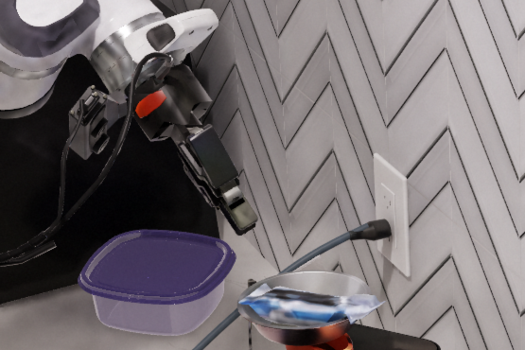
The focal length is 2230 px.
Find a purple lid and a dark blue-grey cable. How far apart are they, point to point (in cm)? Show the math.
Purple lid: at (148, 258), depth ~ 279.4 cm
Dark blue-grey cable: at (197, 349), depth ~ 243.9 cm
Gap across the image ~ 12.9 cm
Depth gap = 279.4 - 243.9 = 35.5 cm
Distance = sqrt(gap across the image**2 + depth gap**2) = sqrt(12.9**2 + 35.5**2) = 37.8 cm
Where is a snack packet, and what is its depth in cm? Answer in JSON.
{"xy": [321, 307], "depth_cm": 211.6}
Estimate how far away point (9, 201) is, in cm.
277.2
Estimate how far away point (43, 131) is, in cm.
275.1
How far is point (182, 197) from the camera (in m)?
2.88
